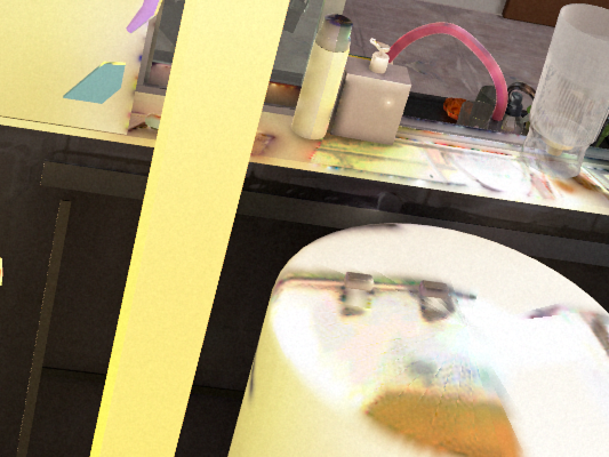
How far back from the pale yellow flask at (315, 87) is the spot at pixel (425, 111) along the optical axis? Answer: Just about 0.78 m.
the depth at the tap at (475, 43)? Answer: It's about 2.58 m away.
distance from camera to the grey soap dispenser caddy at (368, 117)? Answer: About 2.41 m from the camera.
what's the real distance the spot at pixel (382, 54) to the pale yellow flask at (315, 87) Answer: Straight line: 0.13 m.
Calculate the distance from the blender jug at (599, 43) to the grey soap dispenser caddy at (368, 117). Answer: It's about 0.40 m.
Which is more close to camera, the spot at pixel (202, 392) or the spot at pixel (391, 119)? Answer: The spot at pixel (391, 119) is nearer.
